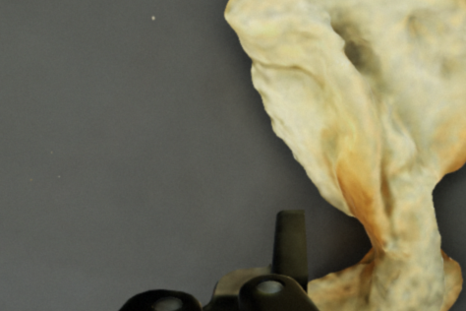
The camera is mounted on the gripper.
To reach the point at column 318, row 207, the hand has to go left.
The gap between the jaw tips and the point at column 129, row 19 is about 9.0 centimeters.
In end-effector coordinates, the vertical delta from the gripper's pointing axis to the point at column 318, row 207 is 0.1 centimeters up.
Along where the gripper points, the separation between its tips and the point at column 318, row 207 is 1.7 centimeters.
